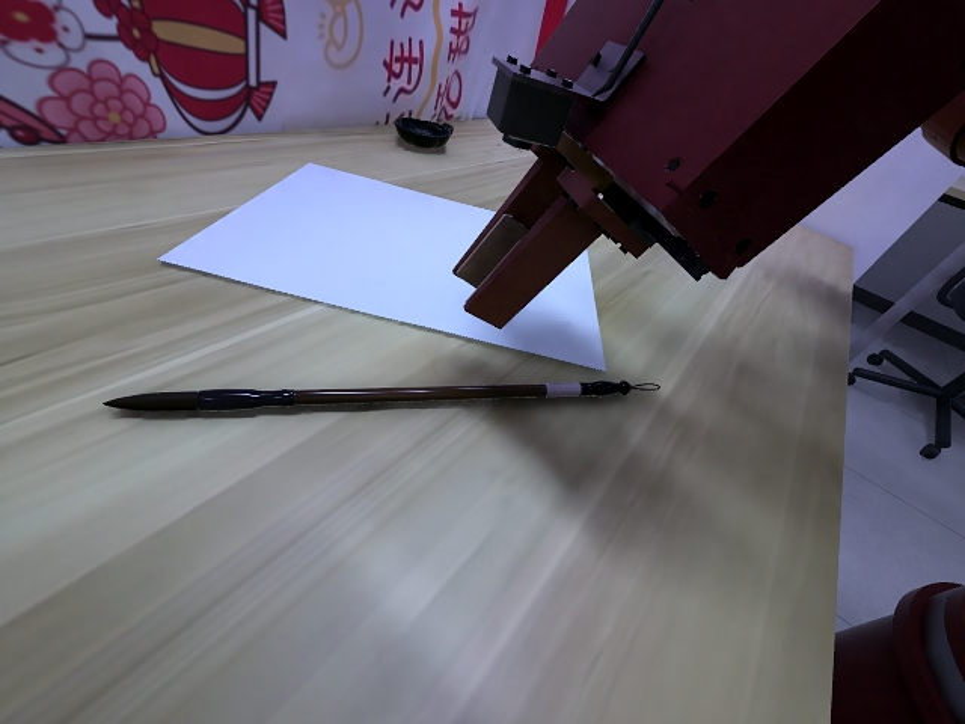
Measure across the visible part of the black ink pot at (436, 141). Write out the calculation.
True span ~ 6.4 cm
Edge pixels: (396, 129), (448, 139)
Apparent span = sqrt((448 - 396)**2 + (139 - 129)**2) = 53 px
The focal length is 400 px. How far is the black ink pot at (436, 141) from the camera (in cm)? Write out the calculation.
Depth = focal length * true span / apparent span = 400 * 6.4 / 53 = 48.3 cm
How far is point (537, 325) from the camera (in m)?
0.28
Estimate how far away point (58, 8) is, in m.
0.28
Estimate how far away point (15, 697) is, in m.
0.11
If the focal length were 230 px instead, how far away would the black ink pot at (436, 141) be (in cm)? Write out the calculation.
Depth = focal length * true span / apparent span = 230 * 6.4 / 53 = 27.8 cm
